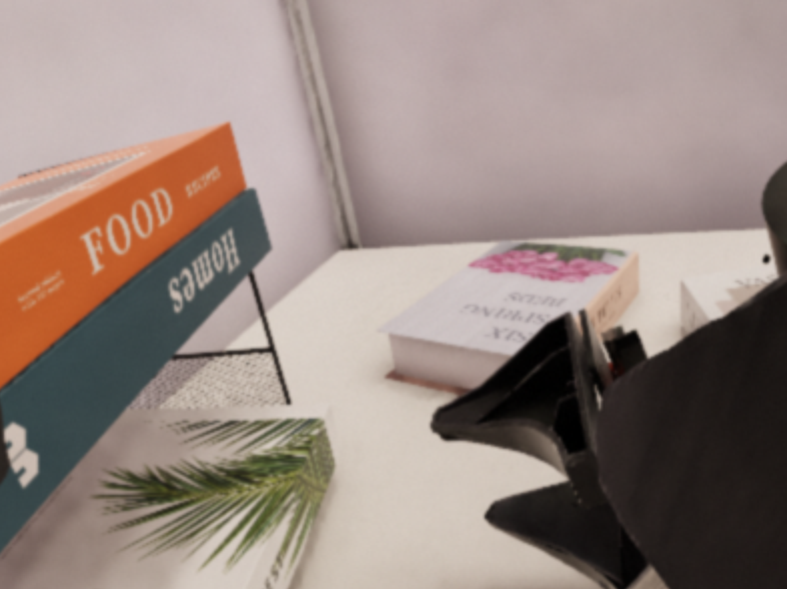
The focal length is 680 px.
**Question:** How far ahead along the tool axis is the orange book seen at (15, 287) from the TCP (centimetres)? Answer in JSON.
**Answer:** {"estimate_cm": 11.9}

**Question:** up or down, end-effector frame, gripper line to the dark teal book seen at (59, 383), how far
Report lengths in centimetres. Answer in JSON. Positive means up.
**Answer:** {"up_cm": -6.2}

**Question:** How far to the left or right of where the gripper is pointing is the dark teal book seen at (59, 383) (centimetres)? Answer in JSON. Use signs: + is right.
**Answer:** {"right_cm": -8.2}

**Question:** Tell me which way, left or right, the TCP should go for the orange book seen at (15, 287). Answer in JSON.
**Answer:** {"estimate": "left"}

